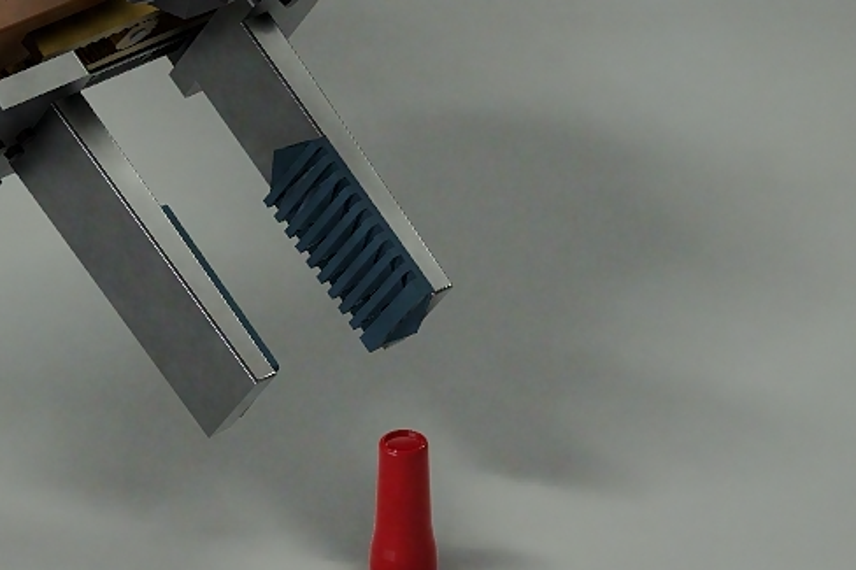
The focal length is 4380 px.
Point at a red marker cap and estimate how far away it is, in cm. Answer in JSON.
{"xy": [409, 518], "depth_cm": 89.0}
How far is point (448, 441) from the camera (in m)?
0.95
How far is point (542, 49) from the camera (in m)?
1.13
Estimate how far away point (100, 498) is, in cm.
93.2
